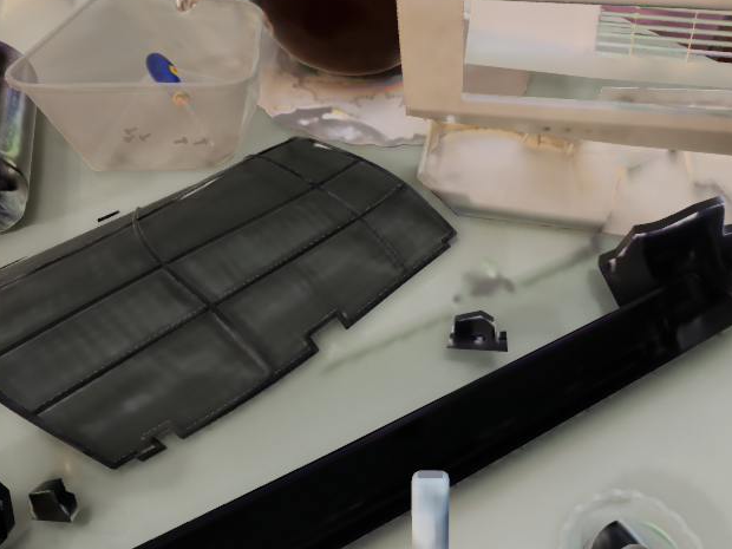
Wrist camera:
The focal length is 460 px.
How far into the scene is the surface at column 618, row 353, counting from the camera? Answer: ~28.4 centimetres
Okay, how far behind the dark grey gridded panel at column 58, row 319 does the surface at column 497, row 185 sit? Answer: ~9.8 centimetres
What is the depth value of the translucent plastic tub at column 211, row 112? Answer: ~43.7 centimetres
Depth comparison between the surface at column 359, row 492 and the surface at column 649, row 93: which is farther? Answer: The surface at column 649, row 93
Of the surface at column 95, row 452 and the surface at column 13, row 201, is the latter farther from the camera? Yes or no? Answer: Yes
How far does the surface at column 622, row 334 lie from the point of view of this shot? Answer: ~28.5 centimetres
Taking depth into account, what's the distance between the translucent plastic tub at column 211, row 112 and the dark grey gridded panel at column 58, row 319? Answer: ~20.8 centimetres
